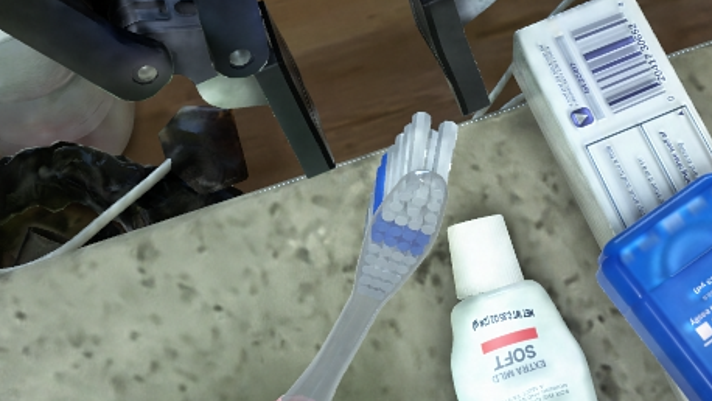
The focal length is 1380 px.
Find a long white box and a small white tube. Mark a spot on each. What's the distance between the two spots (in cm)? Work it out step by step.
Long white box: pixel (617, 67), depth ~ 36.2 cm
Small white tube: pixel (518, 328), depth ~ 34.9 cm
Difference in the image plane ~ 7.2 cm
Depth difference = 36.2 - 34.9 = 1.3 cm
Straight-line distance = sqrt(difference in the image plane**2 + depth difference**2) = sqrt(7.2**2 + 1.3**2) = 7.3 cm
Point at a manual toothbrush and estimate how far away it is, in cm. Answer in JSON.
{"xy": [397, 219], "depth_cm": 21.3}
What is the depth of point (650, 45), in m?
0.36
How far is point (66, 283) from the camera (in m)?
0.38
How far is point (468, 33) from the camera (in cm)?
132.8
